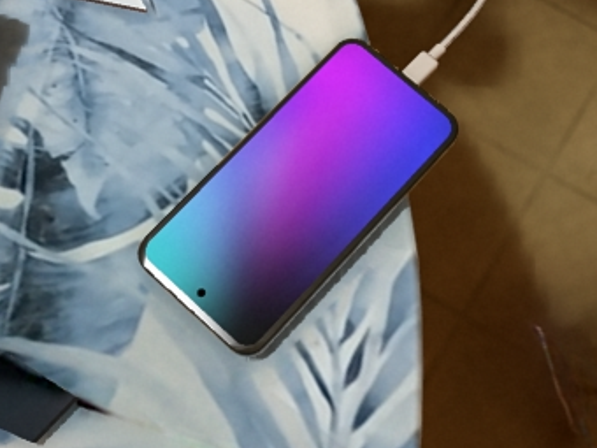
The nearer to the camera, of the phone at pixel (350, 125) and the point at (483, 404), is the phone at pixel (350, 125).
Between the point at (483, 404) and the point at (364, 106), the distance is 76.3 centimeters.
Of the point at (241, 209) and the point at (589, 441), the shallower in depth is the point at (241, 209).
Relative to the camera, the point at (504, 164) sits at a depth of 126.6 centimeters.
